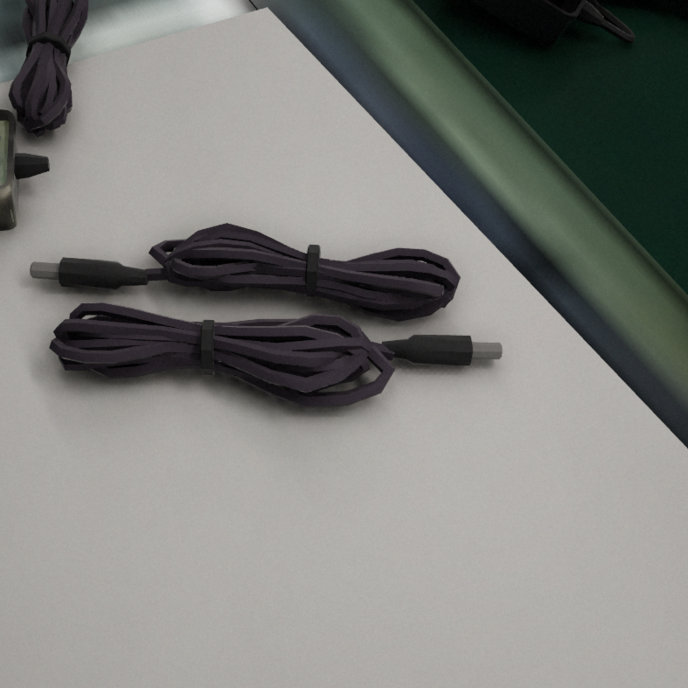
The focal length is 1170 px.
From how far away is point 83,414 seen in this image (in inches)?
13.97

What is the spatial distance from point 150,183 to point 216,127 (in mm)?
38

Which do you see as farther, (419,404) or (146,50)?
(146,50)

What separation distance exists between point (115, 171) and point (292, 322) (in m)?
0.107

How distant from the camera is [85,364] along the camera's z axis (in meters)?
0.354

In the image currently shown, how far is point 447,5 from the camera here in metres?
0.522

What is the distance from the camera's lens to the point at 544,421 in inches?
14.14

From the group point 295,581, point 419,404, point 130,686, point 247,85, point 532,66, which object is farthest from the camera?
point 532,66

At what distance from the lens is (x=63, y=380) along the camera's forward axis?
1.190 feet

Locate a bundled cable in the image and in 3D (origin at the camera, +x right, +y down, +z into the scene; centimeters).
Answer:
(50,34), at (-11.2, -11.8, 44.7)

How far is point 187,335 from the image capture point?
0.355 m

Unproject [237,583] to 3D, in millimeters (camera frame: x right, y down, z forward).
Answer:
(-29, 66, 321)

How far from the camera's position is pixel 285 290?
0.390 metres

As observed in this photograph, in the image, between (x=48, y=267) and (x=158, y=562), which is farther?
(x=48, y=267)

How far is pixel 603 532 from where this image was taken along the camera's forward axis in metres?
0.335

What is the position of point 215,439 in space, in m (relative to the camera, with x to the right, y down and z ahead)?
(-0.039, 0.029, 0.351)

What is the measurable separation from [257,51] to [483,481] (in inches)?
8.56

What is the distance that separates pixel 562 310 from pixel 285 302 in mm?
96
